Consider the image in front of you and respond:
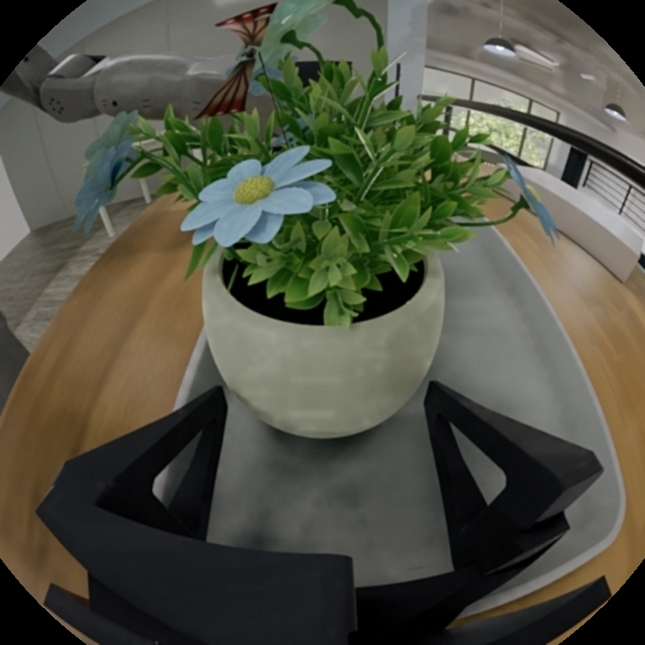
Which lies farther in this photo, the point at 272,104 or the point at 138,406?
the point at 272,104

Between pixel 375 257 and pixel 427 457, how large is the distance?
0.107m

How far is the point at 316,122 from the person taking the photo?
0.217ft

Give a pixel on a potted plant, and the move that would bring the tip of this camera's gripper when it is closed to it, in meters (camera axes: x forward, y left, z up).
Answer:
[359,301], offset (-0.030, -0.010, 0.038)

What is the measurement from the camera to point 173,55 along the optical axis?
18.3 cm

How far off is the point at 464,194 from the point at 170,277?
46.1 centimetres

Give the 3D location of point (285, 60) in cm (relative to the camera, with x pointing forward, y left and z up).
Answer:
(7.1, 1.4, 10.1)

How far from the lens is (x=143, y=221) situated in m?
0.338

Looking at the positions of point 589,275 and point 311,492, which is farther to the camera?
point 589,275

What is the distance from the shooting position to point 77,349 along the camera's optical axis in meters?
0.176

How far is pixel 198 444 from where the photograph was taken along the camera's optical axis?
0.096m

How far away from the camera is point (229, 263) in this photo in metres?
0.121

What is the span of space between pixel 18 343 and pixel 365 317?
0.627m

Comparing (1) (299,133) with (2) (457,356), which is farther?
(2) (457,356)

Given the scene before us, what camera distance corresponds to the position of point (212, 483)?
0.091 m

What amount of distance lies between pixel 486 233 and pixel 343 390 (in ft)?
0.936

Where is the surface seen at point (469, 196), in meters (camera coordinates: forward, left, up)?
(0.097, -0.062, 0.053)

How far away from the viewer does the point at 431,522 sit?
0.103 metres
